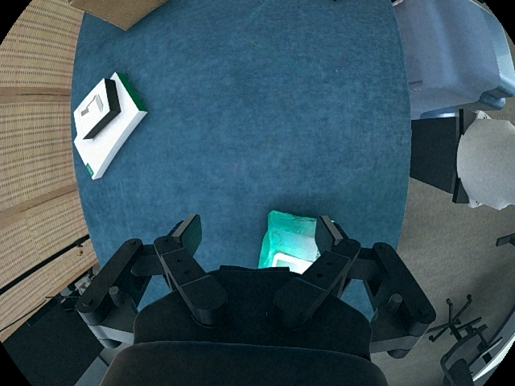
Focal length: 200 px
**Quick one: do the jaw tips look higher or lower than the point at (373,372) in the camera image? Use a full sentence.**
The jaw tips are higher in the camera image.

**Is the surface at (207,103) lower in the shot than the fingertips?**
No.

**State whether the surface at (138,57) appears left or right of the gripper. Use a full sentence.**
Compared with the jaws, the surface at (138,57) is off to the left.

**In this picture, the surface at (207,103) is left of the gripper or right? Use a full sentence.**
To line up with the surface at (207,103), the gripper must shift left.

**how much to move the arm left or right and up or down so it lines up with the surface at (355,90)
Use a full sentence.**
In the wrist camera view, aligning the jaws with the surface at (355,90) takes a move of 13.6 cm right and 13.6 cm up.

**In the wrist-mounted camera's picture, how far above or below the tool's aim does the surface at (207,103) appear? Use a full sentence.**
Aligning the fingers with the surface at (207,103), as seen in the wrist camera, takes a vertical move of 11.4 cm up.

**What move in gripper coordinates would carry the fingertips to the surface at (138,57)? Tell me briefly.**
Move 22.4 cm left, 22.5 cm up and 18.9 cm forward.

